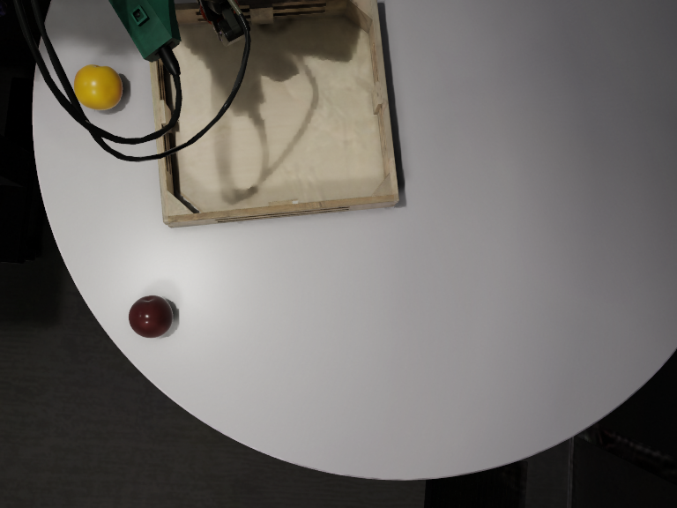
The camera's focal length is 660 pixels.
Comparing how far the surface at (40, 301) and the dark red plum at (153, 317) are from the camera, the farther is the surface at (40, 301).
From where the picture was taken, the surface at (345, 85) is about nine hundred eight millimetres away.
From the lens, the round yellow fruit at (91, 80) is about eight hundred thirty-four millimetres away.
